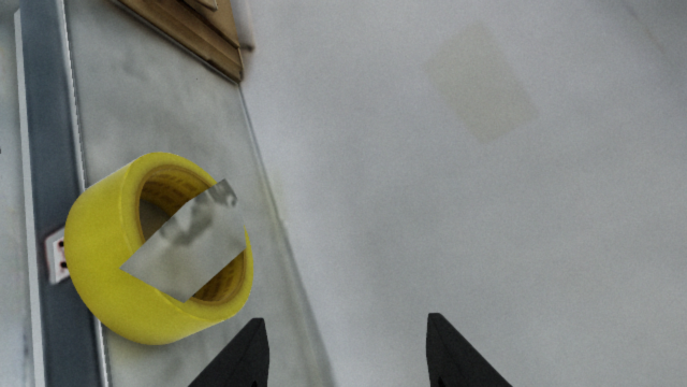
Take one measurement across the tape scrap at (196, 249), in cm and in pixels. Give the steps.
True span ≈ 3.8 cm
Endpoints: (169, 218), (217, 272)
Span in pixels = √((217 - 169)² + (272 - 218)²) = 72 px
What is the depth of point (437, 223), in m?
0.321
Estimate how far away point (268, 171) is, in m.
0.410
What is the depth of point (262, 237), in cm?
36.0
